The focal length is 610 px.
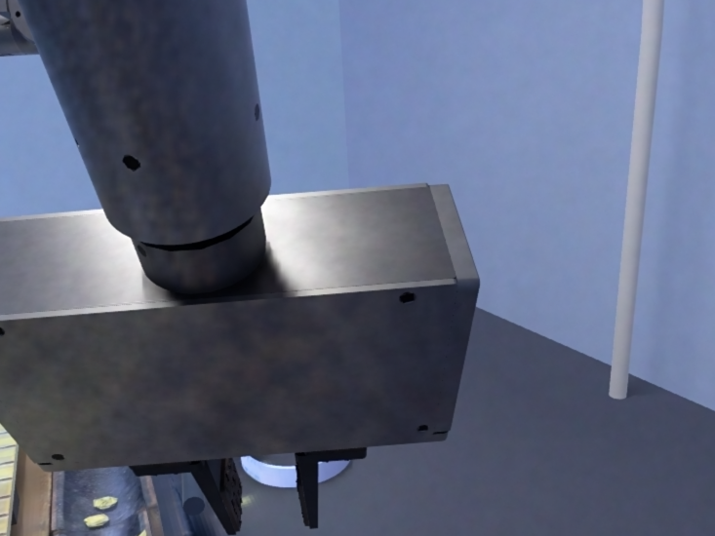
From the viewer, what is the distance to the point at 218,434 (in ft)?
0.66

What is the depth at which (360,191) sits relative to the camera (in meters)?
0.19

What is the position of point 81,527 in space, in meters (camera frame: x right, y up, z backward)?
(-0.191, -0.181, -0.398)

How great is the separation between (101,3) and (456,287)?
103mm

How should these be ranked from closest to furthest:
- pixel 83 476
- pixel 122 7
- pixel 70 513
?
pixel 122 7, pixel 70 513, pixel 83 476

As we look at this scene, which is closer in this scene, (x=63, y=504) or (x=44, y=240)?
(x=44, y=240)

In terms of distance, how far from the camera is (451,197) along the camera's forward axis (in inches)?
7.31

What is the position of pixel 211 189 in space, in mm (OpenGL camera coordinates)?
(-32, 17, -134)

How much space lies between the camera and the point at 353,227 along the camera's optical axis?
17.7 centimetres

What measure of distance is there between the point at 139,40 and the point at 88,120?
0.073 feet

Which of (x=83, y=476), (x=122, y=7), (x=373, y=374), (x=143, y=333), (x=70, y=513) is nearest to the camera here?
(x=122, y=7)

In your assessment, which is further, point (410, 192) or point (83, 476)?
point (83, 476)

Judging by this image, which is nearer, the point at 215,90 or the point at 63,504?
the point at 215,90

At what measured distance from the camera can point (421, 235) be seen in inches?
6.84

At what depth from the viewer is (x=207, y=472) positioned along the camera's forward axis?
0.24 metres

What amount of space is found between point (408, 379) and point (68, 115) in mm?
119

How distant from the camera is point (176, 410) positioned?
0.19m

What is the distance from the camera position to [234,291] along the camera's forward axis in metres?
0.16

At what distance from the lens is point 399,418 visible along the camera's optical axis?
0.670ft

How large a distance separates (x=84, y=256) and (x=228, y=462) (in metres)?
0.14

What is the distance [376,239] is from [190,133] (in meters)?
0.07

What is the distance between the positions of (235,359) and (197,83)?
83mm

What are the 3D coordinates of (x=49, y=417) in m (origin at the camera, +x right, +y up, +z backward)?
(-0.098, -0.048, -0.185)
